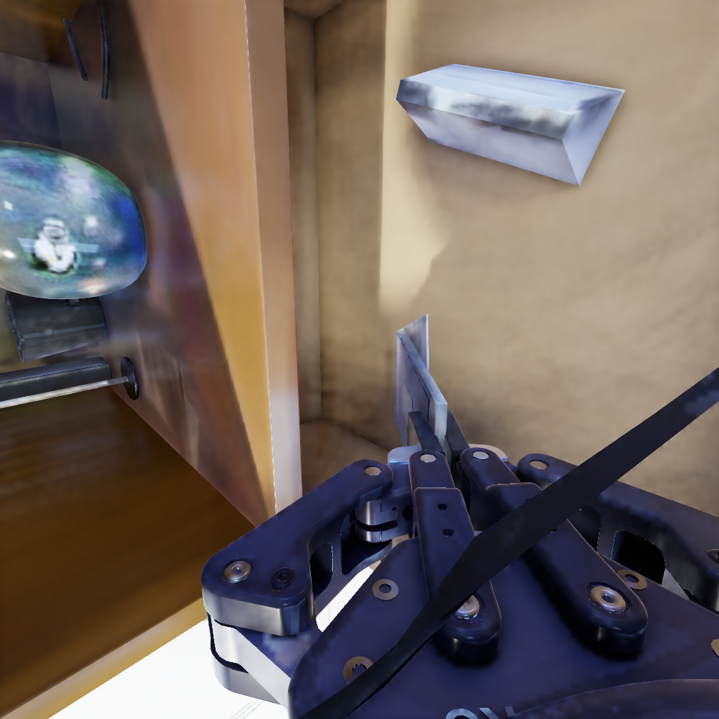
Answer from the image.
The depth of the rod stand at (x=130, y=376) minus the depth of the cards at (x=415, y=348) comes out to 18.4 cm.
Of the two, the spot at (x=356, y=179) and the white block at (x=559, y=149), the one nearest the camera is the white block at (x=559, y=149).
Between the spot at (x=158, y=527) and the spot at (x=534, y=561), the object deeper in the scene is the spot at (x=158, y=527).
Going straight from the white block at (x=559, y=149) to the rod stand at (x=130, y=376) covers 38.4 cm.
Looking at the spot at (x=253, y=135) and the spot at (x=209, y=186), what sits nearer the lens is the spot at (x=253, y=135).
